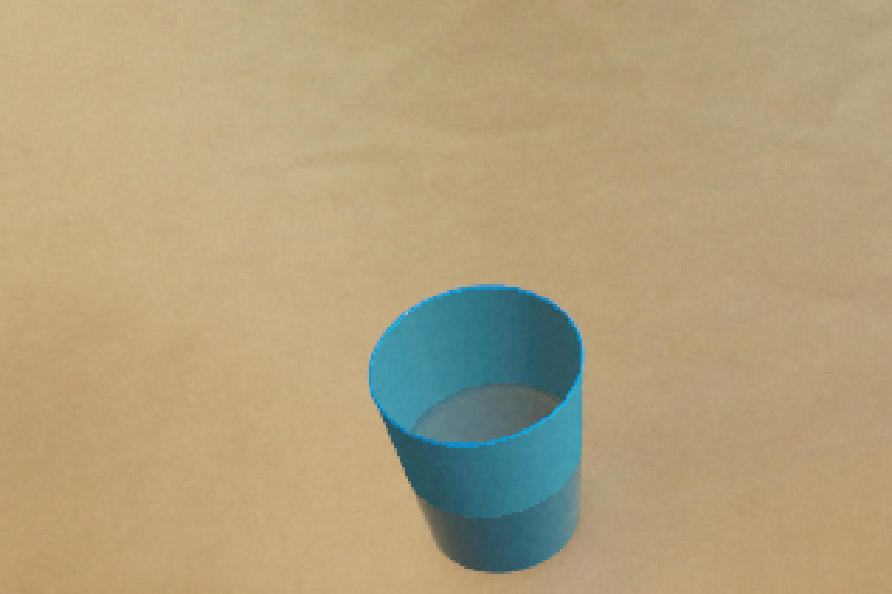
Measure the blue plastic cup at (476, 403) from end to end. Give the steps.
Physical size: about 10.5 cm
Endpoints: (476, 284), (476, 570)
Size in the image = 570 - 284 = 286 px
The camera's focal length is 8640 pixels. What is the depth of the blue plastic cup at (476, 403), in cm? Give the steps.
Depth = focal length * physical size / size in the image = 8640 * 10.5 / 286 = 317.2 cm
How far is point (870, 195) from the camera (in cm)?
330.0
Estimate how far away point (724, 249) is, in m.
3.286
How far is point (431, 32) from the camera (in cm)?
338.3
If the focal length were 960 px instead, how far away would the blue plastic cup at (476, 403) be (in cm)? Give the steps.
Depth = focal length * physical size / size in the image = 960 * 10.5 / 286 = 35.2 cm
